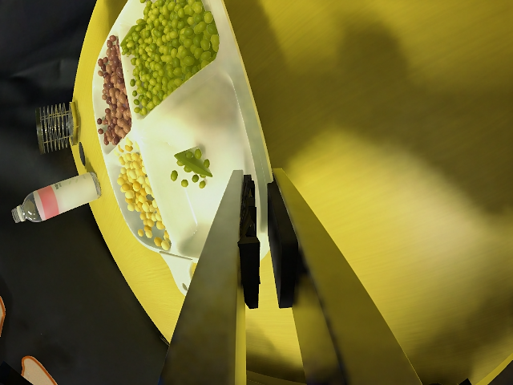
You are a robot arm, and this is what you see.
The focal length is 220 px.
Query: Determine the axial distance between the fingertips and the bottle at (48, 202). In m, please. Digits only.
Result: 0.187
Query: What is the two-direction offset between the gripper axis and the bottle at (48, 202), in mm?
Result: left by 371, down by 88
